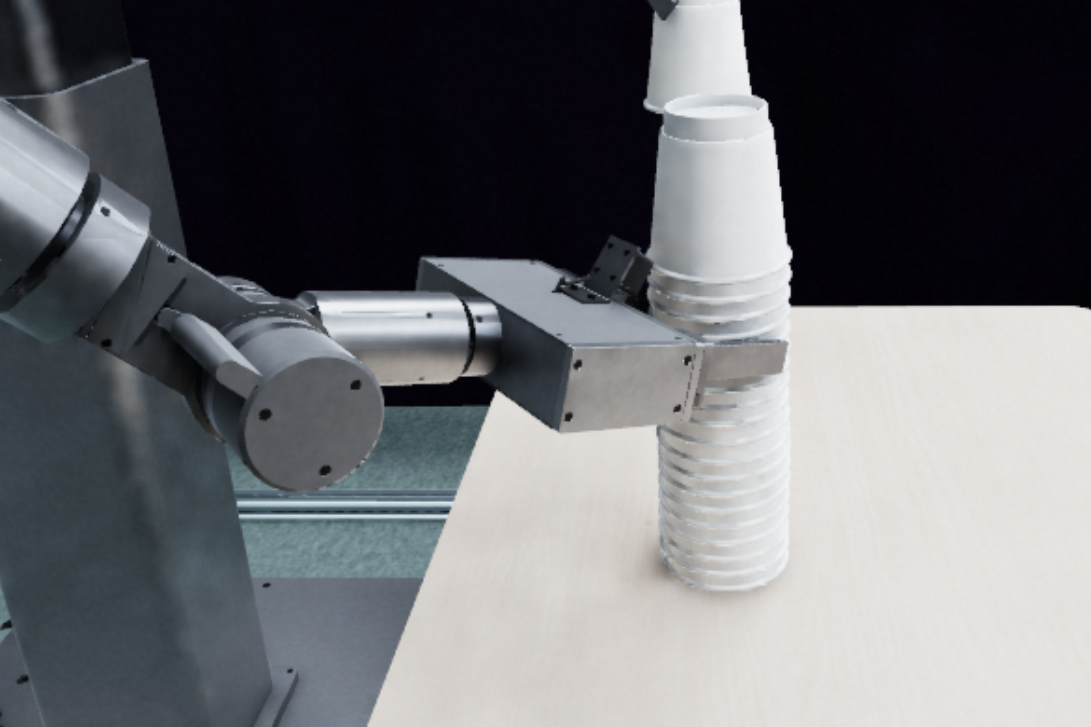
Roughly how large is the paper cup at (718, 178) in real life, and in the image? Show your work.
Physical span ≈ 11.8 cm
Edge pixels: (718, 93), (718, 284)
Span in pixels = 284 − 93 = 191 px
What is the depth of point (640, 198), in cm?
213.7
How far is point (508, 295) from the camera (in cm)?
57.4
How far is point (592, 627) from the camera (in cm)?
67.2
